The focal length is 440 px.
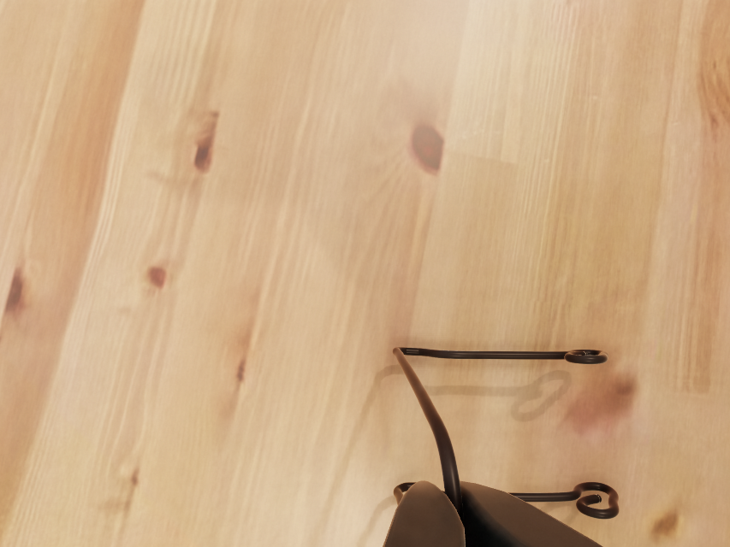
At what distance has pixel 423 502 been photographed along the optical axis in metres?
0.11

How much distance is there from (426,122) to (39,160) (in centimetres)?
23.5

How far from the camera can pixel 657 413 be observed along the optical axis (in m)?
0.28

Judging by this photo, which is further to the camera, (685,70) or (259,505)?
(685,70)

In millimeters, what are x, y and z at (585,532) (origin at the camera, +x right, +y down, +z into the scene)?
(130, 153, 267)

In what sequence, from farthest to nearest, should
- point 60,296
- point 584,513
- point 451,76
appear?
point 451,76
point 60,296
point 584,513

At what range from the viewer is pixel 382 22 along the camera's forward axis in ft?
0.93

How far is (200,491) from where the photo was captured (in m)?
0.25

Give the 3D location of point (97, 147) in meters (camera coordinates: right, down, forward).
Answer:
(-0.160, -0.076, 0.260)

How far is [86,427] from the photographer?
9.68 inches

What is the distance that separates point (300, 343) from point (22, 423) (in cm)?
16.3

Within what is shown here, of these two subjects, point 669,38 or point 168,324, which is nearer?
point 168,324

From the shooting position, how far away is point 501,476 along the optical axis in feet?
0.87

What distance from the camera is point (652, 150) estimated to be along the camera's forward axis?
291 mm

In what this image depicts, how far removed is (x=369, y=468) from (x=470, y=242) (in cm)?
14.8

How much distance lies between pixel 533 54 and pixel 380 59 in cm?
9.9

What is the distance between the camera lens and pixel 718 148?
0.970ft
